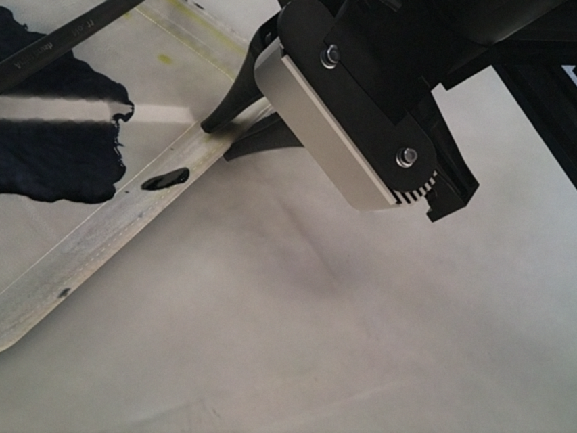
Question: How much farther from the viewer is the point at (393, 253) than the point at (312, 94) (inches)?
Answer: 6.0

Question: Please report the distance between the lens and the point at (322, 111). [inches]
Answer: 14.8

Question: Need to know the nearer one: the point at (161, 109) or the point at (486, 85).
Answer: point at (161, 109)

